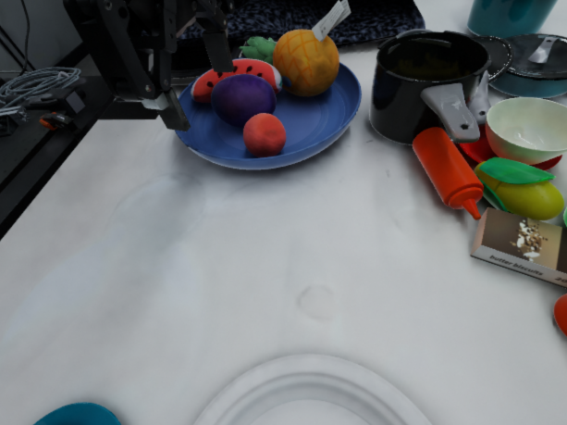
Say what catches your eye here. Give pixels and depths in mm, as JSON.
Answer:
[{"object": "green yellow toy", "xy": [502, 182], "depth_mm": 259}, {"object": "small printed carton", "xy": [531, 254], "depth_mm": 230}, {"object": "black pot", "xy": [401, 89], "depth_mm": 293}, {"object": "purple toy fruit", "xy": [241, 106], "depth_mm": 344}, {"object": "plush pineapple", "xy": [319, 65], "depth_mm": 357}, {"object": "red toy bottle", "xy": [455, 195], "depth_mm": 264}]

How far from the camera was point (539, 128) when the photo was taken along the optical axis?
12.28 inches

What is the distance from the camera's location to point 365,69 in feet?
1.502

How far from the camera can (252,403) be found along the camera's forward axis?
0.651ft

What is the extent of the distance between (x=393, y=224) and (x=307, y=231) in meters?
0.085

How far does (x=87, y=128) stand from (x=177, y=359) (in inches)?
19.97

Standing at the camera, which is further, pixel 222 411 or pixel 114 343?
pixel 114 343

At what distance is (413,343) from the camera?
220 millimetres

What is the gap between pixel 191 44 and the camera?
1.605ft

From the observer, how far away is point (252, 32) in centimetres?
47.6

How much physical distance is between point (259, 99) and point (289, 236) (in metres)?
0.175

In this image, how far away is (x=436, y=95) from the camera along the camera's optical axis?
0.273 meters

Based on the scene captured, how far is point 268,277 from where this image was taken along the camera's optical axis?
265mm

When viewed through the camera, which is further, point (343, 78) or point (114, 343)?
point (343, 78)

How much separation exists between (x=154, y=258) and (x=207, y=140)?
176 millimetres

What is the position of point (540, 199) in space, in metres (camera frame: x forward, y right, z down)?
(0.238, 0.211, -0.011)

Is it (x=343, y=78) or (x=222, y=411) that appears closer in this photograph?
(x=222, y=411)

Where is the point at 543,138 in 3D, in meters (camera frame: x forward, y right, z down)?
(0.310, 0.278, -0.079)
